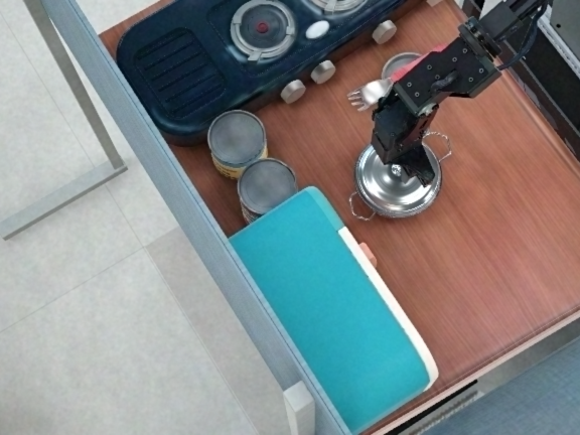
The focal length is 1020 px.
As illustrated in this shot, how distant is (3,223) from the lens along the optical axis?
1.86m

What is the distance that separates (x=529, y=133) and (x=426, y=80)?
0.31 metres

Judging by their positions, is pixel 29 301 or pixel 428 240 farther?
pixel 29 301

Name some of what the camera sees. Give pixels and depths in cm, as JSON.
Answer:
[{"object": "silver pot", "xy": [404, 214], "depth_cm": 112.3}, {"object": "pineapple can", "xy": [226, 144], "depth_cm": 113.4}]

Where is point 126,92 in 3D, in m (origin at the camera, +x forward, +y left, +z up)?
(0.885, 0.142, 0.109)

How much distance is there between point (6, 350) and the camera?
1812 mm

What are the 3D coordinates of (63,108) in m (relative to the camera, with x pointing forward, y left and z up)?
(1.952, 0.434, 0.210)

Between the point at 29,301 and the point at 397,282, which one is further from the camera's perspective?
the point at 29,301

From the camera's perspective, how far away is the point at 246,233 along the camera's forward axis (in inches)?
39.62

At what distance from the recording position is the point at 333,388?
94.9cm

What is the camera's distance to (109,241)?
1.87 metres

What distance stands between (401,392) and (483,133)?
0.36m

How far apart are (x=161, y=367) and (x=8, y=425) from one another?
281mm

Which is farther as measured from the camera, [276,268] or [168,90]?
[168,90]

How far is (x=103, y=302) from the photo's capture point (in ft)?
6.02

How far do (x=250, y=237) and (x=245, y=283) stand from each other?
0.17 metres

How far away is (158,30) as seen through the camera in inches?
46.74

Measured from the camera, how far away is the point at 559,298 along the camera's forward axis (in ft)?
3.69
